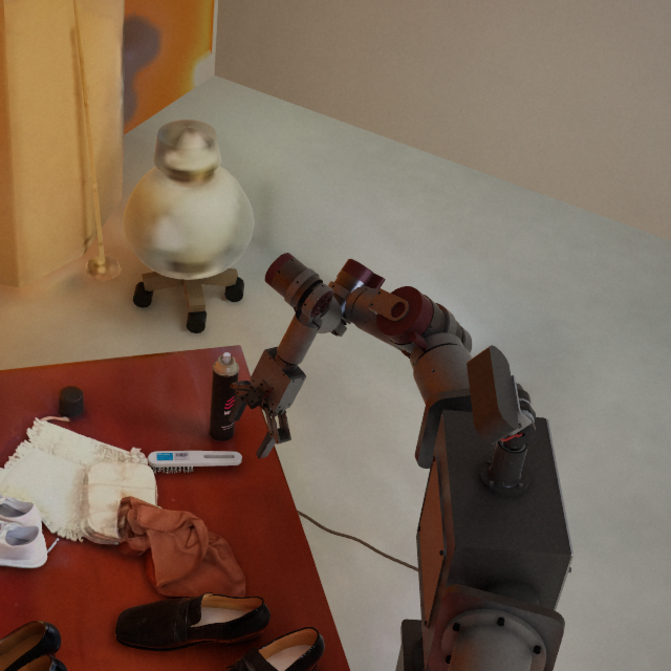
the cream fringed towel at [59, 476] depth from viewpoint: 7.9 feet
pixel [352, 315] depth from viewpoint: 7.9 feet
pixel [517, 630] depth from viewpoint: 5.5 feet
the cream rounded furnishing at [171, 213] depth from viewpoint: 12.4 feet
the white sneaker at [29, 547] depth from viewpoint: 7.3 feet
